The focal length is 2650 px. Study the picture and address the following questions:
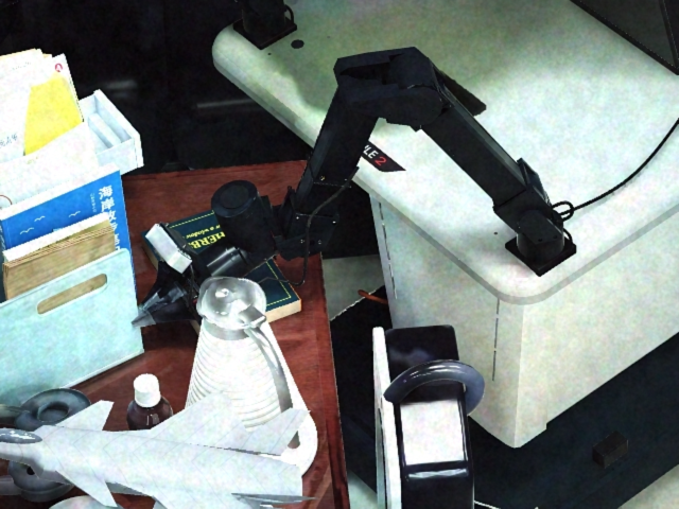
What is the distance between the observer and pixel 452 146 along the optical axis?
3.271 meters

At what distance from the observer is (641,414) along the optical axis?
13.311ft

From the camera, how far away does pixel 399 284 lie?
4.040 m

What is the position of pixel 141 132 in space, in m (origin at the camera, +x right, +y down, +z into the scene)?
(-0.320, -0.198, 4.280)

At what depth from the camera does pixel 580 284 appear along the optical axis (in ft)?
12.787

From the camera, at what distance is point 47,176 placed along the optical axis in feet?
10.797

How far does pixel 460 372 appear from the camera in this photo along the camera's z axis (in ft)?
9.970

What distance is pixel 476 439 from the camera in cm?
404.6

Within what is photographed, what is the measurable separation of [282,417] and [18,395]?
1.421 feet

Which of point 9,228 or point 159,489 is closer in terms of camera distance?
point 159,489

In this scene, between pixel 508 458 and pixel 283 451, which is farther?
pixel 508 458

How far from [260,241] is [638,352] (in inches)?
38.85

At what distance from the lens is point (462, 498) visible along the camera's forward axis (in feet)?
9.990

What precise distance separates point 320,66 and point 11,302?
2.447 ft

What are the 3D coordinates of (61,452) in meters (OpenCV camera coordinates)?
(-0.307, 0.218, 2.917)

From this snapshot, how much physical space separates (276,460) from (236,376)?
12.7 centimetres

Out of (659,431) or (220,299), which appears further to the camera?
(659,431)

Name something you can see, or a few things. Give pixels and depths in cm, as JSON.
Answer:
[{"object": "black white upright appliance", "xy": [435, 416], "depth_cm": 305.6}, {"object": "grey model airplane", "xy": [207, 450], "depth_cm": 299.1}]
